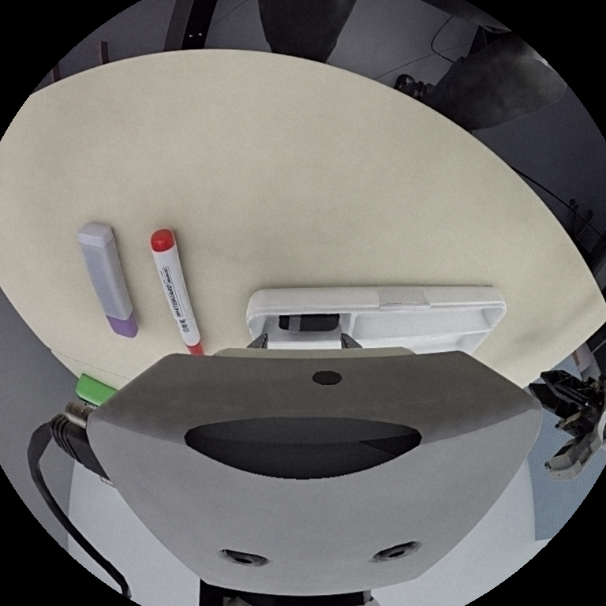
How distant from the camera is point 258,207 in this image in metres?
0.11

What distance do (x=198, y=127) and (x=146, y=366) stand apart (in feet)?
0.95

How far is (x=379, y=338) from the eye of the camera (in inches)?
6.33

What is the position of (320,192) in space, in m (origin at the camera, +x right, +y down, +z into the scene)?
(0.008, -0.053, 0.104)

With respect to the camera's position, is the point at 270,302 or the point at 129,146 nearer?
the point at 129,146

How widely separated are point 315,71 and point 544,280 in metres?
0.24

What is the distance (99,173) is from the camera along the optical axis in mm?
82

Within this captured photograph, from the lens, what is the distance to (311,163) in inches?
3.66

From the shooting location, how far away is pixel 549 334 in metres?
0.21

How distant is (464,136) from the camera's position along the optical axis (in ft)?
0.24

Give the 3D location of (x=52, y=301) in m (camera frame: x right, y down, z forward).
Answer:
(-0.284, -0.002, 0.160)

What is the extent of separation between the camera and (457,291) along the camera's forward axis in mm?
142

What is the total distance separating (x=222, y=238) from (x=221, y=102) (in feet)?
0.24

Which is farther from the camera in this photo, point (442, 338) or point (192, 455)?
point (442, 338)

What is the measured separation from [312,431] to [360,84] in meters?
0.11

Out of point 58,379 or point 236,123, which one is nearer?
point 236,123

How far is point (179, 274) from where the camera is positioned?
12.9 cm
